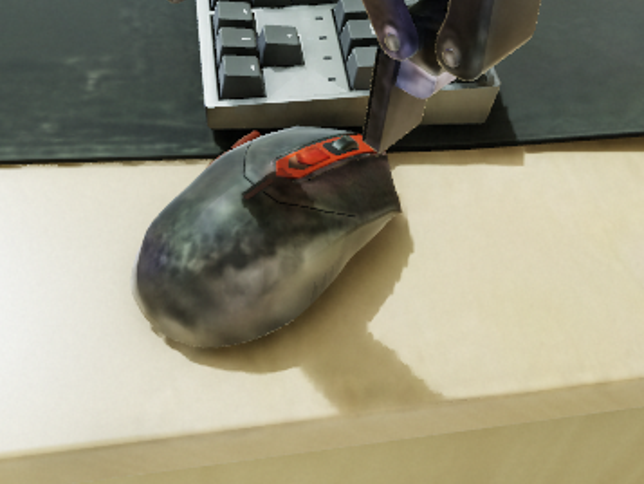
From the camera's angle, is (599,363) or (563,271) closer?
(599,363)

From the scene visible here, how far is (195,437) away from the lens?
0.309m

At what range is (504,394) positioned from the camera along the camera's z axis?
326 millimetres

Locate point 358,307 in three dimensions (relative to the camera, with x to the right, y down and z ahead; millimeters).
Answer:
(14, 26, 346)

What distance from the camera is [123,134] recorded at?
391 mm

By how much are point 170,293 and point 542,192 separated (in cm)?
17.6

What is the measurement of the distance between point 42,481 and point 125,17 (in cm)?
23.2

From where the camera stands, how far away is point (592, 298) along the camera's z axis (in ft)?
1.174

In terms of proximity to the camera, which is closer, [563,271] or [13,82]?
[563,271]

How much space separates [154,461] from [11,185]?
13.3cm

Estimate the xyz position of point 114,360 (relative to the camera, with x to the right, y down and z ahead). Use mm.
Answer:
(-74, 43, 324)

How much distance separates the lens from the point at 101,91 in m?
0.407

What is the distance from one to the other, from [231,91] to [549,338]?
170 millimetres

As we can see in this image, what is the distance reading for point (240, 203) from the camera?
323 mm

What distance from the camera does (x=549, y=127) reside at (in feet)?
1.361

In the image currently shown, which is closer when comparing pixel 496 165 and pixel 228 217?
pixel 228 217

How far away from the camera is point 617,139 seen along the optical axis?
421 millimetres
